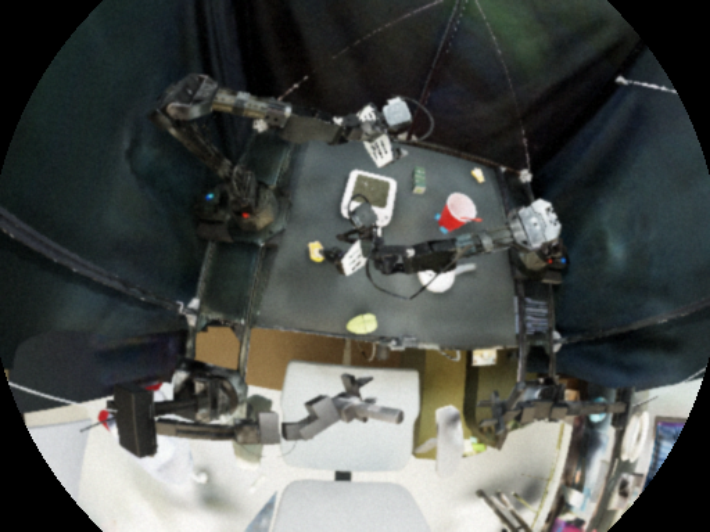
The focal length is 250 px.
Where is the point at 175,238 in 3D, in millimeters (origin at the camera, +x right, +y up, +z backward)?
(-437, 66, -504)

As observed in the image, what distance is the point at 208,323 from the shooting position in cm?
61.1

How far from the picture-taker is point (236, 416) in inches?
20.46

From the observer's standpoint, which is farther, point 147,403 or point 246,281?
point 246,281

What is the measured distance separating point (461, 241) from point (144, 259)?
0.650 meters

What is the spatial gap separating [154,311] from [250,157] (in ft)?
2.044

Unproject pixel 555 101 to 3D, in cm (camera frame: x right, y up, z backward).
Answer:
(70.9, 58.2, -55.5)

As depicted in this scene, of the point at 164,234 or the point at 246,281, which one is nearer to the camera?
the point at 164,234

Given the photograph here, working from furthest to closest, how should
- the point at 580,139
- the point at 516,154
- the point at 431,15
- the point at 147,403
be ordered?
the point at 516,154 > the point at 580,139 > the point at 431,15 > the point at 147,403

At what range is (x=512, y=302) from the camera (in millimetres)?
740

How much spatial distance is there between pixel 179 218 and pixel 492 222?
101.1 cm

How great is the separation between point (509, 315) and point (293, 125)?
0.822m

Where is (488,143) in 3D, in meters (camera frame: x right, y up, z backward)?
(0.542, 0.497, -0.839)

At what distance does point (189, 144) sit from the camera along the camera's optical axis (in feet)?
1.266

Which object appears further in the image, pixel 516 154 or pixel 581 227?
pixel 516 154

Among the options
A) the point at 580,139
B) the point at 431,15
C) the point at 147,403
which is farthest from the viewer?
the point at 580,139

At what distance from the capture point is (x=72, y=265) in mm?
190

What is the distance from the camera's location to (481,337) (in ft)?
2.263

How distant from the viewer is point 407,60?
0.576m

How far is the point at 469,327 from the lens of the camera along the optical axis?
696 millimetres

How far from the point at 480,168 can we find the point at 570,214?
42.6 centimetres

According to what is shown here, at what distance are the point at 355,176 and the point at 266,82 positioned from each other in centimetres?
47.4

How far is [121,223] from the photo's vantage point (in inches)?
11.90
